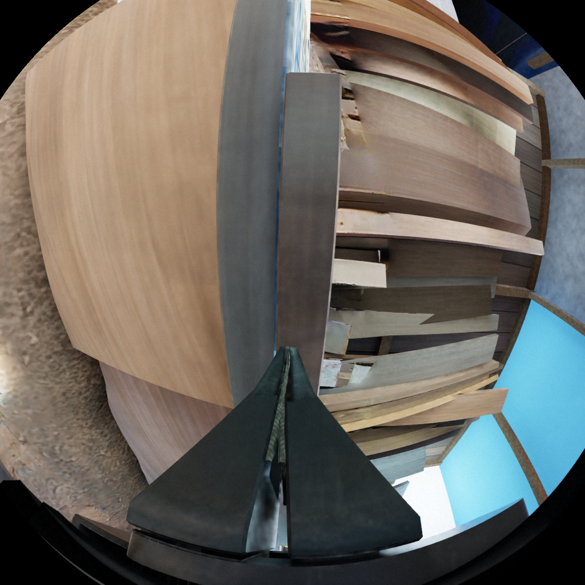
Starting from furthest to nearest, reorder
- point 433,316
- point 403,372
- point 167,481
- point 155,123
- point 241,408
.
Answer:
point 433,316
point 403,372
point 155,123
point 241,408
point 167,481

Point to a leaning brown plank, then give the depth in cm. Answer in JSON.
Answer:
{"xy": [377, 413], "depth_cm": 92.7}

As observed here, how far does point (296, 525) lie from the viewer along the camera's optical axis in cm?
2.3

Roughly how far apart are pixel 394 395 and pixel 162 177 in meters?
1.098

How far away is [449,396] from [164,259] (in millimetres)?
1422

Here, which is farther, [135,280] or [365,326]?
[365,326]

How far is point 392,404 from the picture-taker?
941 mm

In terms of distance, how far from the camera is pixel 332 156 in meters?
0.105

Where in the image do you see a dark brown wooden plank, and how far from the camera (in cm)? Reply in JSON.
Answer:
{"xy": [307, 272], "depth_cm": 12.7}

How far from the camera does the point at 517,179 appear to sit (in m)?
1.017

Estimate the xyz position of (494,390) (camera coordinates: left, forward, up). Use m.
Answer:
(-1.278, 1.061, -0.624)

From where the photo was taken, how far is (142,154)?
170 mm

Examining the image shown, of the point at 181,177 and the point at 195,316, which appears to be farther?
the point at 195,316

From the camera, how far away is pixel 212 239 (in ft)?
0.649

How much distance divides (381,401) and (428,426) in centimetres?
67.4

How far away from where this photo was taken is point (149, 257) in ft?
0.686

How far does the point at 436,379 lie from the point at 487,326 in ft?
2.098

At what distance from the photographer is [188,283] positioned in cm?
21.5

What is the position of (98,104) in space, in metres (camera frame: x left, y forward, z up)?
(0.216, 0.147, 0.209)
